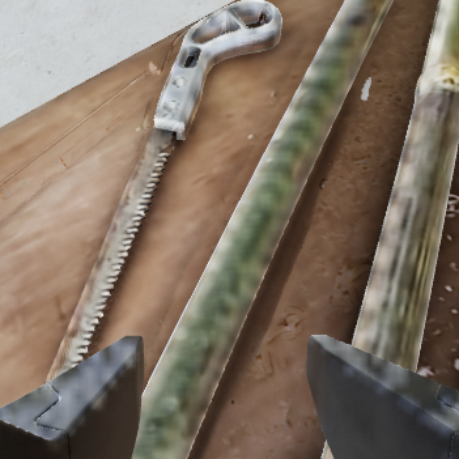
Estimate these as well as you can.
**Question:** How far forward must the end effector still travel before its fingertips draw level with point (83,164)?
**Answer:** 22.0 cm.

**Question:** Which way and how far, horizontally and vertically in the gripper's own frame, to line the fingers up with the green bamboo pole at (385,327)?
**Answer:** 8.1 cm right / 3.3 cm down.

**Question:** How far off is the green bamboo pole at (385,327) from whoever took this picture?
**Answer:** 20.8 cm.

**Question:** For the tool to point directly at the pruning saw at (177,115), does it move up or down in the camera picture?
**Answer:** Up.

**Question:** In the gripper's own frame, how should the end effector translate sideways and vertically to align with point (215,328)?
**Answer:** 0.4 cm right / 3.4 cm down.

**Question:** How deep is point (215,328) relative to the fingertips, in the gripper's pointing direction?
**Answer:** 9.4 cm.

